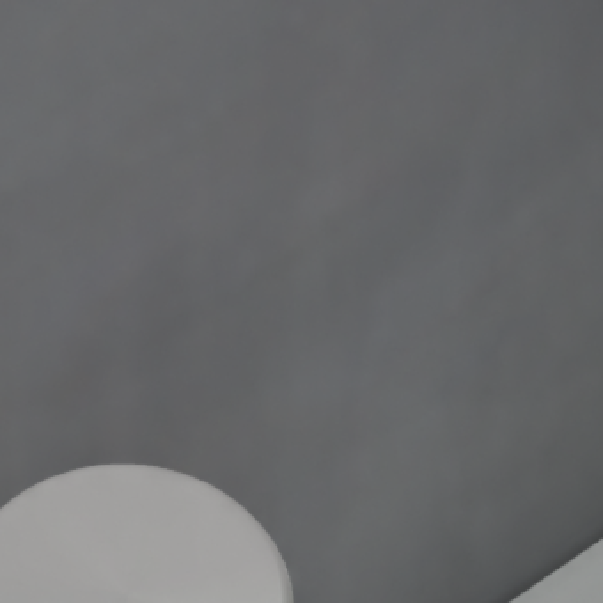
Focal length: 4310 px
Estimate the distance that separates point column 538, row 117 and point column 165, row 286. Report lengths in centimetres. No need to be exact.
Approximately 7cm
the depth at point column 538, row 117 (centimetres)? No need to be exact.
Approximately 61cm
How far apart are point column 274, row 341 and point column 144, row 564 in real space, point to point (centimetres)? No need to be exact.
Approximately 12cm
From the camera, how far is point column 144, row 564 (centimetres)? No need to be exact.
Approximately 48cm
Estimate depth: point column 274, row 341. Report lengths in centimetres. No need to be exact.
Approximately 60cm
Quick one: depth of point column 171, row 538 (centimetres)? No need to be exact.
Approximately 48cm
